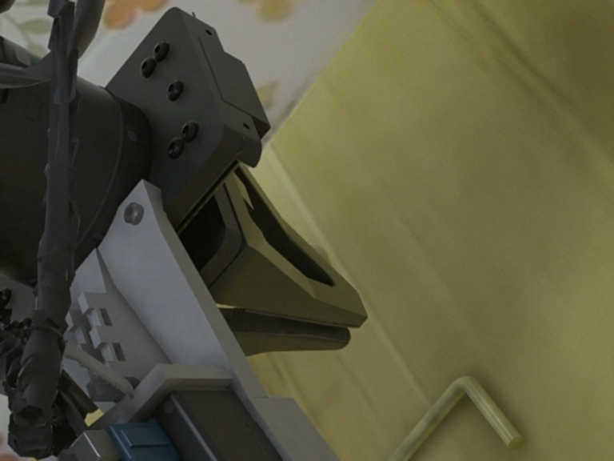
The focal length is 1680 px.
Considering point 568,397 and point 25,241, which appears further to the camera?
point 568,397

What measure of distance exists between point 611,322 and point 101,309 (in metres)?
0.18

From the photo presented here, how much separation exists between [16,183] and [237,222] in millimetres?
62

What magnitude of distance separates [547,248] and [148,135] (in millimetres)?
163

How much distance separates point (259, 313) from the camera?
0.47 metres

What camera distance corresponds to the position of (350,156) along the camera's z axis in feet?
2.14

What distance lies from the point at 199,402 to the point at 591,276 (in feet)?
0.60

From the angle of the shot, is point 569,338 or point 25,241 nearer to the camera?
point 25,241

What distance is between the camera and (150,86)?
0.46m

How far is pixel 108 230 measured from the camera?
1.423 feet

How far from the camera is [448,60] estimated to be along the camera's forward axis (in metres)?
0.63

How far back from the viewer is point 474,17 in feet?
2.06

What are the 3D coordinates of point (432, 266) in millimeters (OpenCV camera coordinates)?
(44, 13, 589)

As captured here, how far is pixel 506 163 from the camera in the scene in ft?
1.91

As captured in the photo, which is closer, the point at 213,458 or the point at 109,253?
the point at 213,458

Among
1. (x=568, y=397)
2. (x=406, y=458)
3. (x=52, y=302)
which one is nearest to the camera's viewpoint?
(x=52, y=302)

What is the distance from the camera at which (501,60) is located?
60.5cm

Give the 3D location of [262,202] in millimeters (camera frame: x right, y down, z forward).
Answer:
(-13, -8, 496)

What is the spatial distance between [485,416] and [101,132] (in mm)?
172

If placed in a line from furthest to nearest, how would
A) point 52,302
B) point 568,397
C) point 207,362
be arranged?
point 568,397
point 207,362
point 52,302

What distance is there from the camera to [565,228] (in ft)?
1.79

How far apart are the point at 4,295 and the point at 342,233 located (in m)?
0.19

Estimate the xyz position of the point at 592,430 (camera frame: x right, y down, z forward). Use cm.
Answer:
(8.6, 6.0, 50.4)
